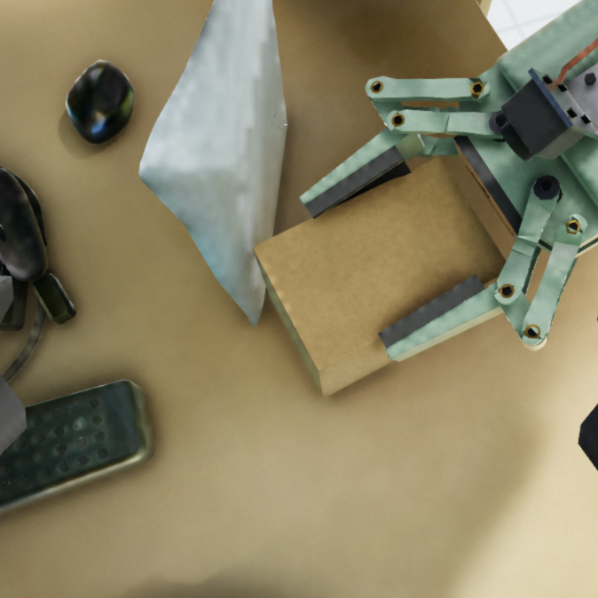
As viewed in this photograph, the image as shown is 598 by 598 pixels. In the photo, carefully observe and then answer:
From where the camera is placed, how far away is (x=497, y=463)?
0.346 m

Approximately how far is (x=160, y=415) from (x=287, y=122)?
0.194 meters

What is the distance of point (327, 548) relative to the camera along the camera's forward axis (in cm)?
34.0

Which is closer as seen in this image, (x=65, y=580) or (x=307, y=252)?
(x=307, y=252)

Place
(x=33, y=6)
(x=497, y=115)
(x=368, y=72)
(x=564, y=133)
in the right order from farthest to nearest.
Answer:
(x=33, y=6), (x=368, y=72), (x=497, y=115), (x=564, y=133)

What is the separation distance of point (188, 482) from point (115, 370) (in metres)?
0.075

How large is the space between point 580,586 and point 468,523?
0.064 meters

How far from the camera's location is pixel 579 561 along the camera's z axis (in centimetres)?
32.9

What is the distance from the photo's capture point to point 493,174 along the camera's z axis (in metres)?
0.276

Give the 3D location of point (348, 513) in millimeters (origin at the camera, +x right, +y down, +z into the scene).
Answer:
(26, 112, 344)

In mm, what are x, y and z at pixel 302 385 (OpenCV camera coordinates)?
(3, 48, 366)

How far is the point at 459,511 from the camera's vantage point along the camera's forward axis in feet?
1.117

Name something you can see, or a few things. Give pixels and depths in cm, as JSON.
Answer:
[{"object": "pale blue-white bag", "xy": [216, 134], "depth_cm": 24.4}]

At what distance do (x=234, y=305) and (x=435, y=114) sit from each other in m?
0.161

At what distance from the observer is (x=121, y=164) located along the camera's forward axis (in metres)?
0.415

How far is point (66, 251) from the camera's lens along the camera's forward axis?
399mm

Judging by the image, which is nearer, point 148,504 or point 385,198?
point 385,198

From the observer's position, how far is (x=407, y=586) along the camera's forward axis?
0.332 meters
